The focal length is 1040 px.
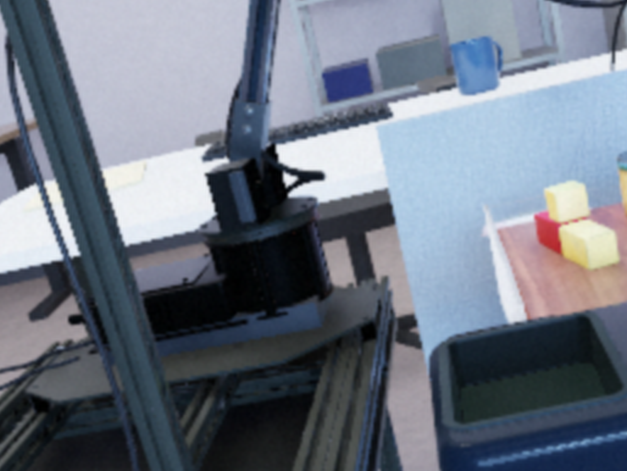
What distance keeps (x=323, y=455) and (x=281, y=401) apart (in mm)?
218

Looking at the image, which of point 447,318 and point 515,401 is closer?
point 515,401

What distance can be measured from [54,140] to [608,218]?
62.6cm

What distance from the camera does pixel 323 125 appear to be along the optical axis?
1.919 meters

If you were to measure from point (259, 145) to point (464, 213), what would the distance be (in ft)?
1.613

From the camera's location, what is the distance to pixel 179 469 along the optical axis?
60.7cm

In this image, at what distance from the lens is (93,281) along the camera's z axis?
58.4cm

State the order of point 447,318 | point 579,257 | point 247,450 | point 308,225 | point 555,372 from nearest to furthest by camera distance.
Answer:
1. point 555,372
2. point 247,450
3. point 308,225
4. point 579,257
5. point 447,318

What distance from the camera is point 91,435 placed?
2.856 ft

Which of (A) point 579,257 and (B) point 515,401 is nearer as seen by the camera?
(B) point 515,401

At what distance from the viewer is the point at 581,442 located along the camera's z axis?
50.2cm

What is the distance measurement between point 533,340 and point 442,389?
98mm

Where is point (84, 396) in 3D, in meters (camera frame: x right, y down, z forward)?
(-0.172, 0.121, 0.780)

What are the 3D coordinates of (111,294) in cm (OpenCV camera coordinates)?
(-11.4, 3.4, 59.1)

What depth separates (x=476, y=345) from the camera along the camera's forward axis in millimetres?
661

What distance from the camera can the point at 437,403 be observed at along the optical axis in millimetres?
578

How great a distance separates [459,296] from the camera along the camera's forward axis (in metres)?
1.256
